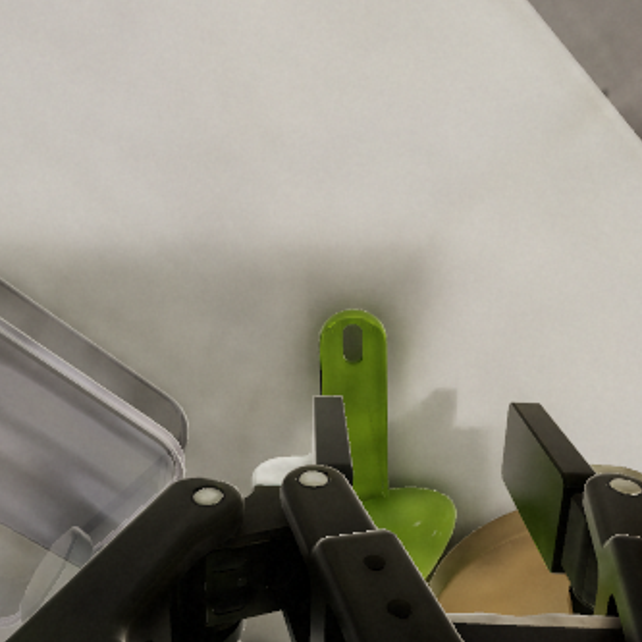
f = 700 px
> How far off is the point at (606, 326) from the fingertips in each gripper direction in centimeters? Reply in plain English.
Estimate: 5.4 cm right, 1.8 cm up and 2.8 cm forward.
> to point at the point at (243, 444) how must the gripper move in left right and up down
[centimeters] Reply in plain English.
Slide 4.6 cm left and 2.4 cm down.
> What's the forward offset of the point at (243, 444) from the fingertips along the tool axis in centimeters? Reply in plain English.
3.9 cm.
